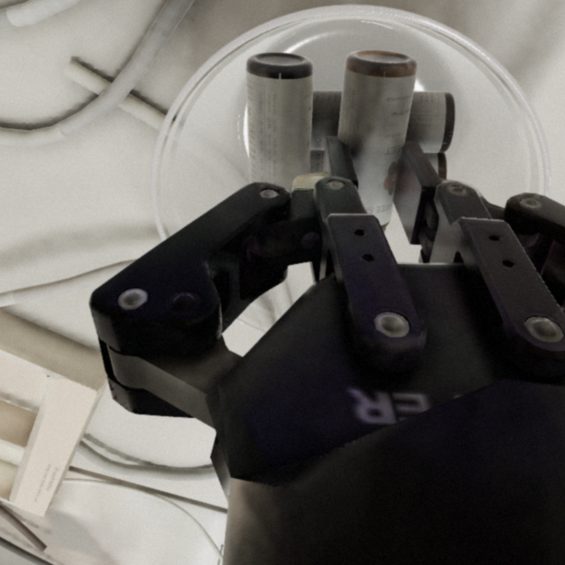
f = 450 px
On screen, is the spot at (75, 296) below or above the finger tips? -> below
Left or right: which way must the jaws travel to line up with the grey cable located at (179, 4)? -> left
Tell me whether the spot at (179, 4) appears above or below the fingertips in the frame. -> above
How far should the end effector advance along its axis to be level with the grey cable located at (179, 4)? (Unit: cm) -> 2.5 cm
